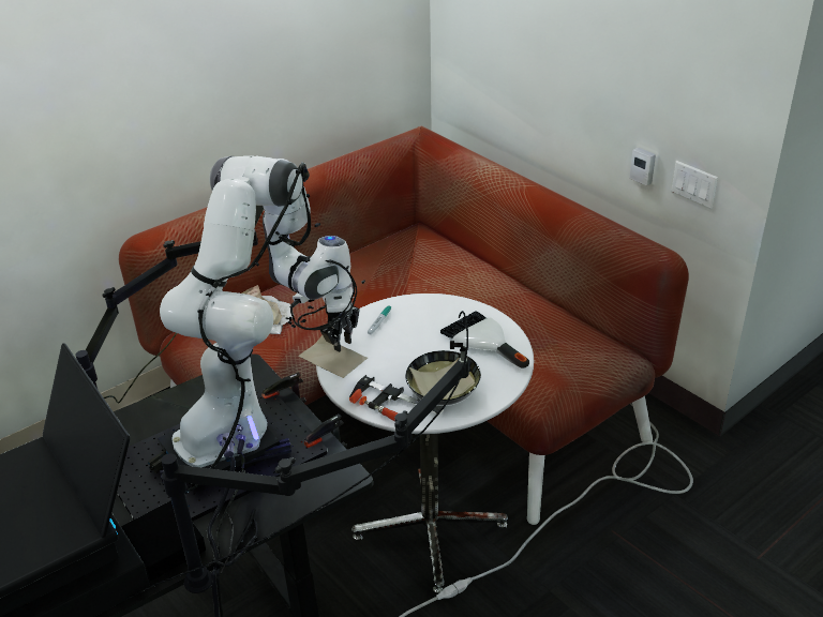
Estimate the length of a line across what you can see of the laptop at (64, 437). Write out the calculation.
Physical span ≈ 46.9 cm
Edges: (64, 342), (64, 566)
Span in pixels = 566 − 342 = 224 px
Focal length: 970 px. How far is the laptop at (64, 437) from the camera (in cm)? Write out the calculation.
Distance = focal length × physical span ÷ span in pixels = 970 × 46.9 ÷ 224 = 203.1 cm
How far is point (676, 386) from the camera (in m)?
3.553
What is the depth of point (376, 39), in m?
3.701
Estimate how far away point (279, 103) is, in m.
3.537
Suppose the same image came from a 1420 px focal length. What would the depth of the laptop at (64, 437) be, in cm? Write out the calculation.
Distance = focal length × physical span ÷ span in pixels = 1420 × 46.9 ÷ 224 = 297.3 cm
